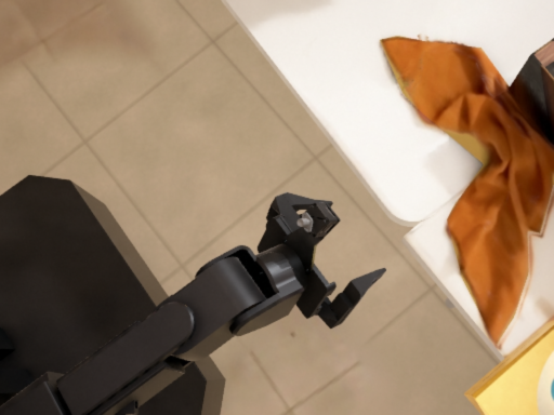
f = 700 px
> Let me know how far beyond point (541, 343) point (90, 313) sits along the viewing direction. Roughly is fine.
56 cm
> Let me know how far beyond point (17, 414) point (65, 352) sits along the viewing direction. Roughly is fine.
64 cm
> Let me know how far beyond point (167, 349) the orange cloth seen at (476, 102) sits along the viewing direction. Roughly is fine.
20 cm
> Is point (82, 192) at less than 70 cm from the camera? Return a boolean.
False
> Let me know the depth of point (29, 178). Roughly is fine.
140 cm
